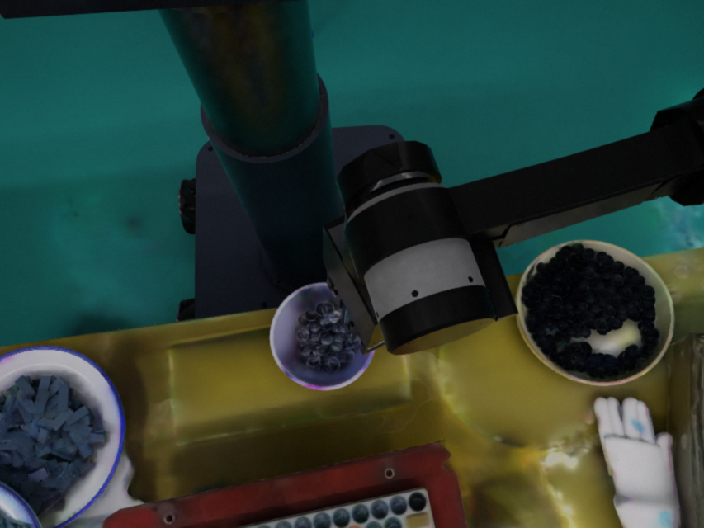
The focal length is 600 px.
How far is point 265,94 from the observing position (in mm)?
593

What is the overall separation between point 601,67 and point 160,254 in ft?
4.43

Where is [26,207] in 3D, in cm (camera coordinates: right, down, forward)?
(-87.6, -15.2, 161.8)

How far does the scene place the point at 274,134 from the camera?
0.67m

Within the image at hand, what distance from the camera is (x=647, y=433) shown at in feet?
2.24

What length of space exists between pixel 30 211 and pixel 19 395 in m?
1.07

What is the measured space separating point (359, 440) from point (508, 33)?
4.768ft

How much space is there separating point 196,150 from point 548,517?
4.357ft

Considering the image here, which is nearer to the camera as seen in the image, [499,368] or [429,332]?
[429,332]

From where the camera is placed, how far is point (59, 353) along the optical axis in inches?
28.35

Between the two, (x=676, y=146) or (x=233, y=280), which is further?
(x=233, y=280)

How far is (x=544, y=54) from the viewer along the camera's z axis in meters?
1.74

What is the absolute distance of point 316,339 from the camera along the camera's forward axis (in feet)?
2.40

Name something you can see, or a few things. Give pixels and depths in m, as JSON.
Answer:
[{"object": "white glove", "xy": [650, 493], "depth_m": 0.658}]

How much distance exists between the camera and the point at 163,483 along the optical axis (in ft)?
2.29

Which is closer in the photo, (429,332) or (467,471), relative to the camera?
(429,332)

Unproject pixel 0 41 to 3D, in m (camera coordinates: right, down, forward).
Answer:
(-1.040, -0.658, 1.778)

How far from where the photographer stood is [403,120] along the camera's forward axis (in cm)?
167.9
